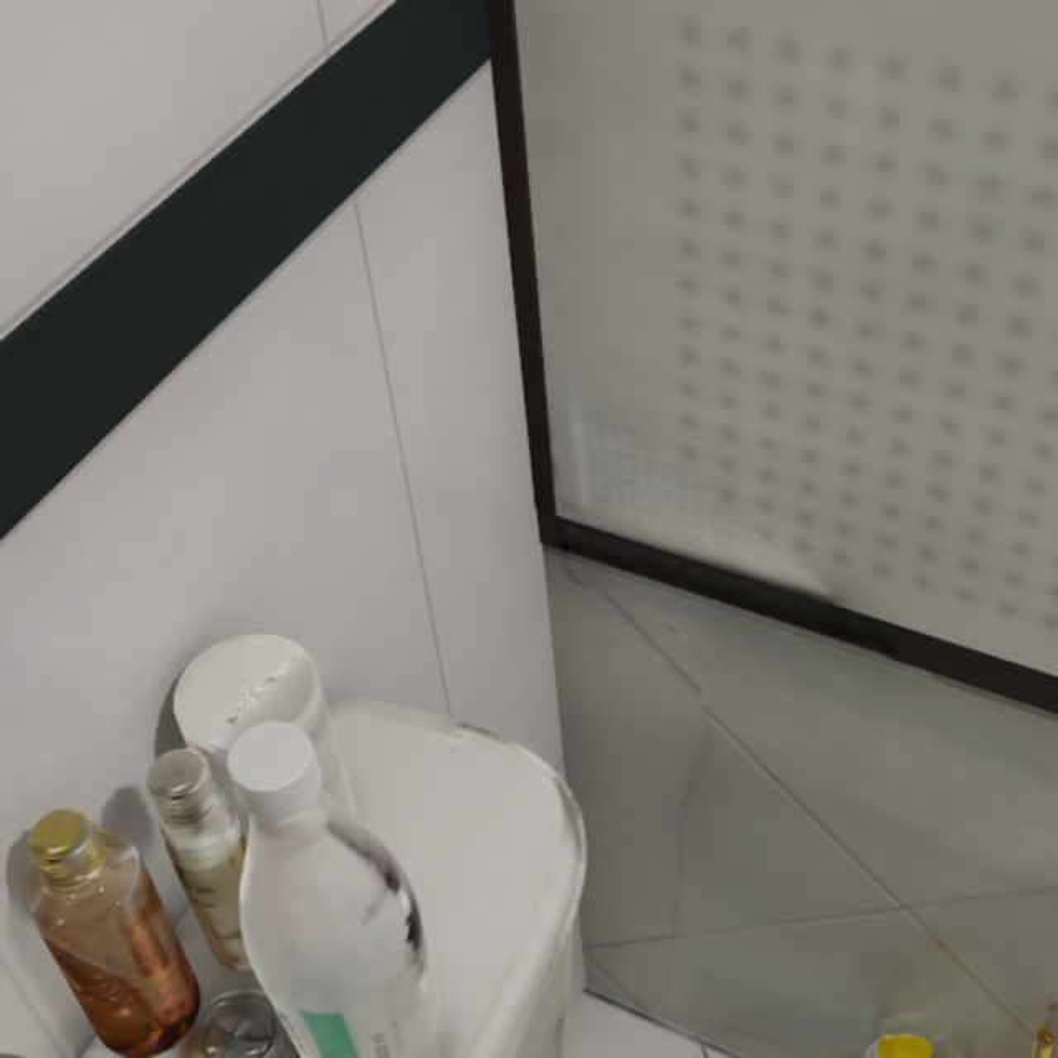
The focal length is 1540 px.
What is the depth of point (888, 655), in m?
0.936
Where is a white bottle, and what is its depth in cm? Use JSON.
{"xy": [352, 898], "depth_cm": 55.2}
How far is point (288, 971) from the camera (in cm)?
56.3
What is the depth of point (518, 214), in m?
0.831
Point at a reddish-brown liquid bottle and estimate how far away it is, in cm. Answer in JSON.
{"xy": [111, 931], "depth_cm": 60.7}
